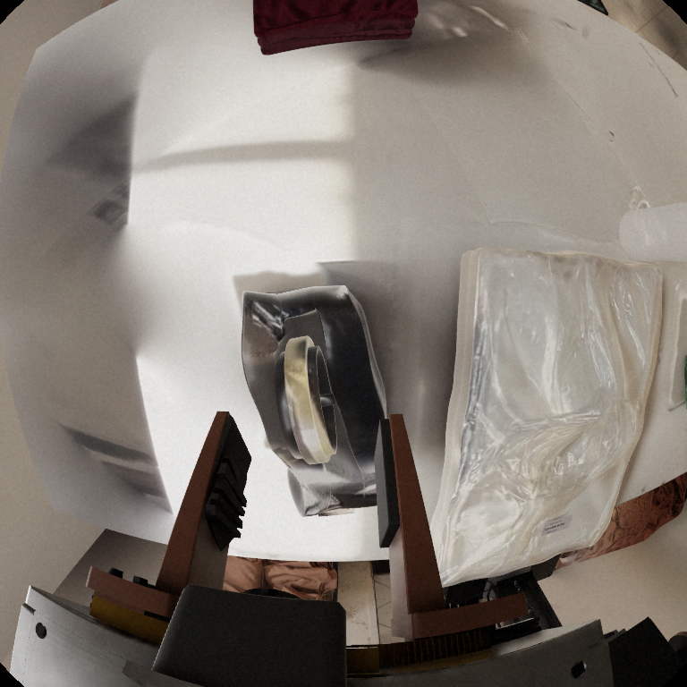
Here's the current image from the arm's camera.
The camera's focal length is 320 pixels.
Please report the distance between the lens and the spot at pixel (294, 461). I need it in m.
Maybe 0.237 m.
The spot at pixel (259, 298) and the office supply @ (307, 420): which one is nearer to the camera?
The nearer one is the office supply @ (307, 420).
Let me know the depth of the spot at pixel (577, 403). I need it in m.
Looks like 0.233 m.
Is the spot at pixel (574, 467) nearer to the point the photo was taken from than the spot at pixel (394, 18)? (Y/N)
N.
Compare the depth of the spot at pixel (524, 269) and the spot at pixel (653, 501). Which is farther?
It's the spot at pixel (653, 501).
